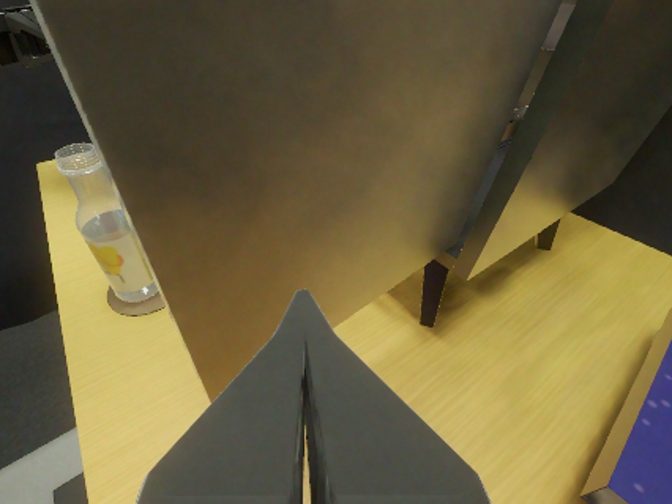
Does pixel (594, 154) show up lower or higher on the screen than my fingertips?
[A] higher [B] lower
[A] higher

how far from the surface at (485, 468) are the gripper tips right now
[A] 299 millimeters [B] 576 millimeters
[A] 299 millimeters

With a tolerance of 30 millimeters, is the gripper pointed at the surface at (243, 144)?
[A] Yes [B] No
[B] No

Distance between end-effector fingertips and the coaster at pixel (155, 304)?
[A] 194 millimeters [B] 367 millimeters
[B] 367 millimeters

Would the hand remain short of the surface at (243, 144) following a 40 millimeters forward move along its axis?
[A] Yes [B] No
[B] No

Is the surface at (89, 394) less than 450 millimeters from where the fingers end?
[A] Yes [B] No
[A] Yes

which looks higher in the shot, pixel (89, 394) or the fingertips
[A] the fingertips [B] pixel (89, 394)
[A] the fingertips

